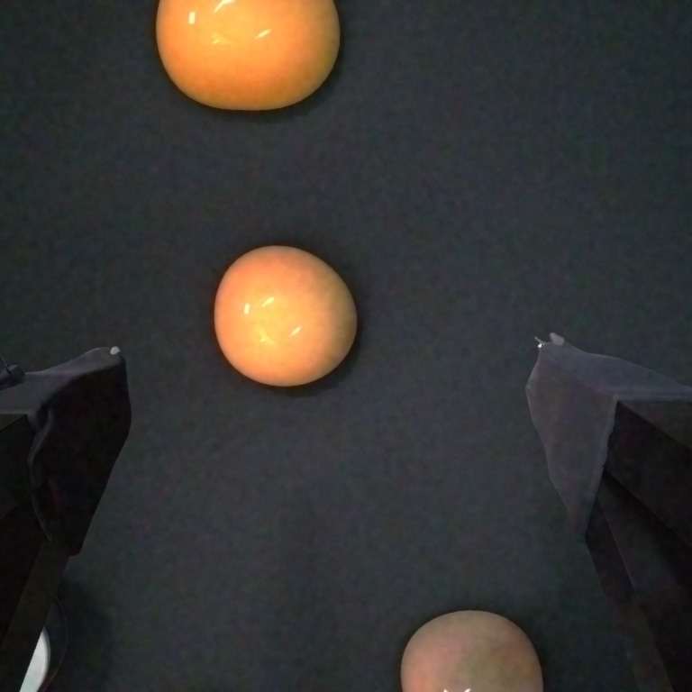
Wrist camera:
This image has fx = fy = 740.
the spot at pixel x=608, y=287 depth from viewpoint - 22 centimeters
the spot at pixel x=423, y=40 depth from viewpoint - 21 centimeters
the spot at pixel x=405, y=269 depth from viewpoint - 22 centimeters
